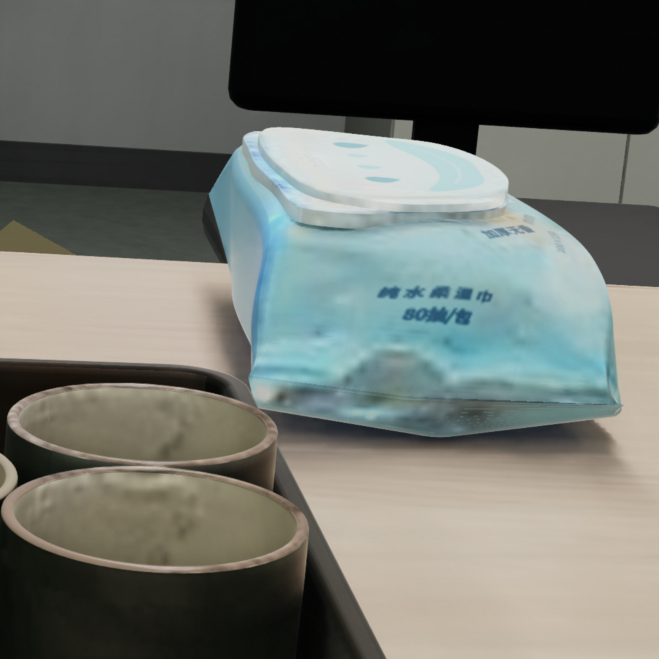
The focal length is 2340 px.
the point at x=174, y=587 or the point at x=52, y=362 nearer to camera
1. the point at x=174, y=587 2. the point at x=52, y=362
1.
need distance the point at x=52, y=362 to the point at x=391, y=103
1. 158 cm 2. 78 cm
1.
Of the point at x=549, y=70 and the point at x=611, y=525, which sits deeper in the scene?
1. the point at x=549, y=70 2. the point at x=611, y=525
1.
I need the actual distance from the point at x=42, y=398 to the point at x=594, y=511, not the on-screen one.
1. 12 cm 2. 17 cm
2.
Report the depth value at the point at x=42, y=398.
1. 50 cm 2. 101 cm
1.
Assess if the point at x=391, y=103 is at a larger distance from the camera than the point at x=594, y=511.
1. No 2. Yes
2.
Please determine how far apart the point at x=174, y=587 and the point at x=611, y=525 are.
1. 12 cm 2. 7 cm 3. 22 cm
3.
